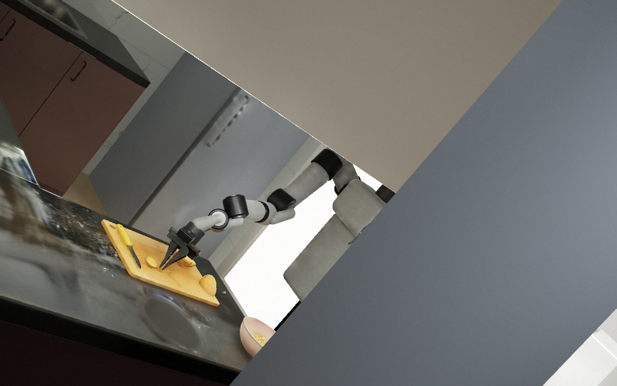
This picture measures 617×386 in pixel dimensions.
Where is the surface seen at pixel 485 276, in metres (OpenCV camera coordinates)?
(0.430, 0.202, 1.929)

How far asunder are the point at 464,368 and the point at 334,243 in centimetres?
59.6

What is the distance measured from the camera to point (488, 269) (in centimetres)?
191.8

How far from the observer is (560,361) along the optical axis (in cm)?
238.4

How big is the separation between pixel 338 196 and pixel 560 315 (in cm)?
76.1

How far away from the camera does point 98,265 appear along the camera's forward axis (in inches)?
75.92

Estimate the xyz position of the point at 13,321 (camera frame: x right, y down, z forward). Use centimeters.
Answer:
(-57.5, 25.1, 155.1)

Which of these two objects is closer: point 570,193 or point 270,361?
point 270,361

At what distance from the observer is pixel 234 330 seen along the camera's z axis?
2.185 m

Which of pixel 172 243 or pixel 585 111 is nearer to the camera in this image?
pixel 585 111

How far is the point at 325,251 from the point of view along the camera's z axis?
8.287 feet

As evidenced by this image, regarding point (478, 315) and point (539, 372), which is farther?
point (539, 372)

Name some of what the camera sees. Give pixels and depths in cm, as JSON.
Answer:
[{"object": "knife", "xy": [119, 227], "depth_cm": 216.2}, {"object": "light brown whole potato", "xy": [209, 279], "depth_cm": 225.2}]

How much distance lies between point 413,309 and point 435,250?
0.173 metres

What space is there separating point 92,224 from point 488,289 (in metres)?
1.039

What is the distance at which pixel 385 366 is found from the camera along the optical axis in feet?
6.362

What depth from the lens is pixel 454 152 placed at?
1615 millimetres

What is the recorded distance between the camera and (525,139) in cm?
170.2
